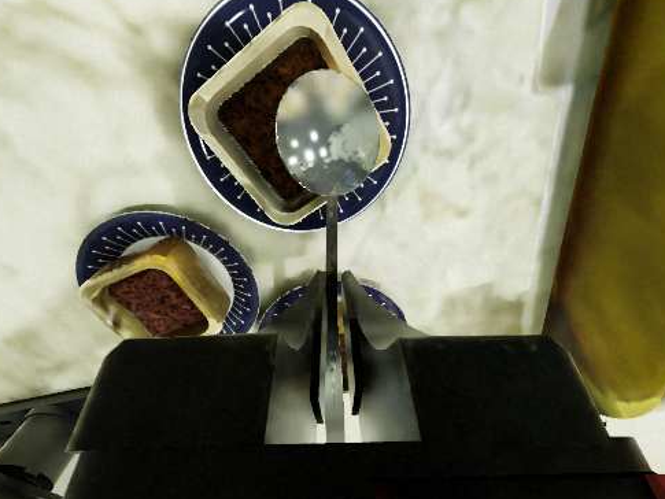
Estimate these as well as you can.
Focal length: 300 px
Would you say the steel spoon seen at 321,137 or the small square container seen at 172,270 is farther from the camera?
the small square container
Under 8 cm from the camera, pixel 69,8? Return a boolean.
false
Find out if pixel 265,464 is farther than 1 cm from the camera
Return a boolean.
true
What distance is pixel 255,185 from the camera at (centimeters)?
19.0 cm
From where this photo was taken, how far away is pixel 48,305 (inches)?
11.0 in
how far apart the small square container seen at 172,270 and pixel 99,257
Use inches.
3.2 in
